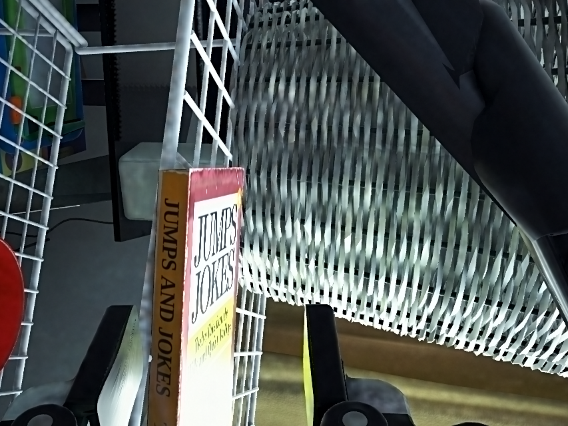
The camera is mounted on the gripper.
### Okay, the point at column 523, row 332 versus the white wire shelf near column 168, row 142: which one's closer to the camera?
white wire shelf near column 168, row 142

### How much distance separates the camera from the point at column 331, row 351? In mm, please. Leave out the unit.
131

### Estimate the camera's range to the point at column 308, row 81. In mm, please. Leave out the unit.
327

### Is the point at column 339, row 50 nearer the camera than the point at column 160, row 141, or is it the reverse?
point at column 339, row 50

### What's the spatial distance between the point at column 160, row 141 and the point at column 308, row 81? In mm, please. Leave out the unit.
757

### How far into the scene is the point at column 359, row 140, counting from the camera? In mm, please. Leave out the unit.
318

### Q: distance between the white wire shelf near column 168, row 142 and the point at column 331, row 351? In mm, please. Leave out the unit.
139

